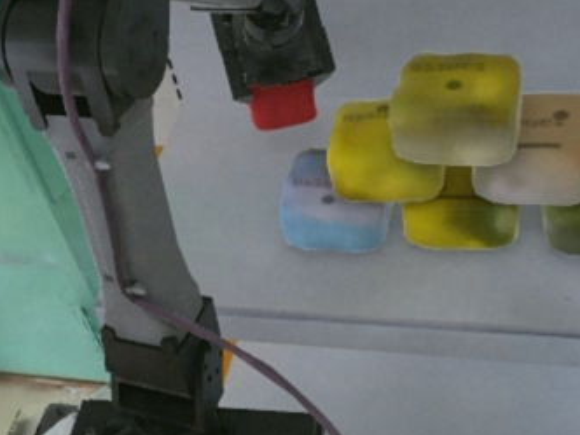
Is it the point at column 448, row 227 or the tissue pack at column 479, row 117 that's farther from the camera?
A: the point at column 448, row 227
B: the tissue pack at column 479, row 117
Answer: A
Where along the depth axis is the point at column 317, row 236, counting from the camera?
A: 33.6 inches
B: 17.3 inches
Answer: A
Say how far the tissue pack at column 479, row 117 is from the point at column 448, row 227.
A: 8.1 inches
B: 5.7 inches
C: 11.7 inches
D: 3.9 inches
Answer: B
The point at column 96, row 248 is how far from the camera?
A: 22.5 inches
B: 11.8 inches
C: 6.2 inches
Answer: A
Report the depth value at the point at column 135, row 400.
A: 61.7 inches
B: 40.2 inches
C: 17.1 inches
D: 26.2 inches
Answer: D
